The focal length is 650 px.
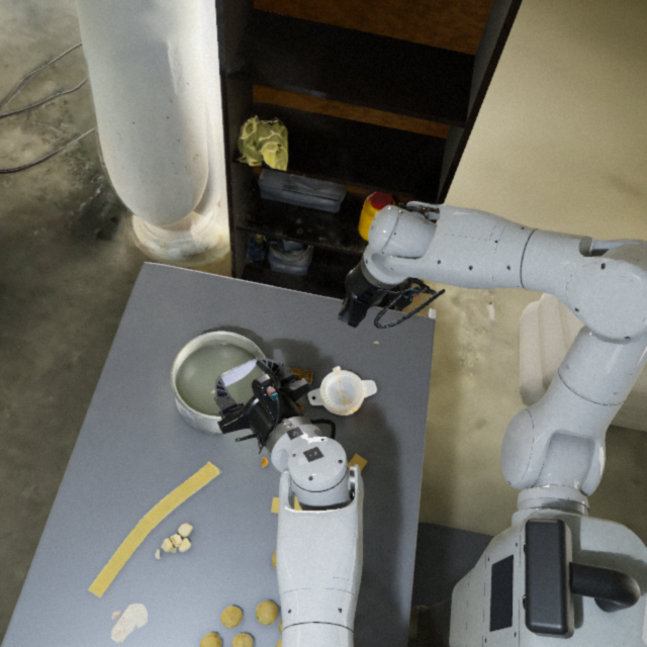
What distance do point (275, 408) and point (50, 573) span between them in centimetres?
51.6

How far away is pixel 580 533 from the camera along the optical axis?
0.820 metres

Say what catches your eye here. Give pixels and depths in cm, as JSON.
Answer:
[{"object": "yellow ball", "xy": [262, 613], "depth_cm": 106.4}, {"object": "yellow dough strip", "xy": [190, 483], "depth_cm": 118.3}, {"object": "white dough scraper", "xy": [246, 369], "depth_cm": 109.0}, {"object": "white dumpling press", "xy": [335, 393], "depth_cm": 129.9}]

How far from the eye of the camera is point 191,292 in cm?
138.5

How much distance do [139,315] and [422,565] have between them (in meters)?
1.245

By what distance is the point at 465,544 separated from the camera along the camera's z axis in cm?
208.5

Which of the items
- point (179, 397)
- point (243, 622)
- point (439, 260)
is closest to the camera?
point (439, 260)

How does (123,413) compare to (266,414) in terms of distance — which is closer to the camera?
(266,414)

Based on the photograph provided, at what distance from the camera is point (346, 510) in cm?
80.6

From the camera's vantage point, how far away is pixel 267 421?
36.56 inches

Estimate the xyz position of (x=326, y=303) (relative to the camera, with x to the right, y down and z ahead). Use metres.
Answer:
(0.005, -0.043, 1.409)

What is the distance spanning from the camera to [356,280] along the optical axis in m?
1.068

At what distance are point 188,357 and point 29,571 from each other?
0.451 metres

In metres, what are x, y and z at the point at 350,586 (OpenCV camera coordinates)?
(0.031, 0.305, 0.753)

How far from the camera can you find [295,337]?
1.360 metres

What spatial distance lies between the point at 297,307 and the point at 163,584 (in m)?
0.601

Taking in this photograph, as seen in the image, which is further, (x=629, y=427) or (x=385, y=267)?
(x=629, y=427)

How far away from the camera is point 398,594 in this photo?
44.57 inches
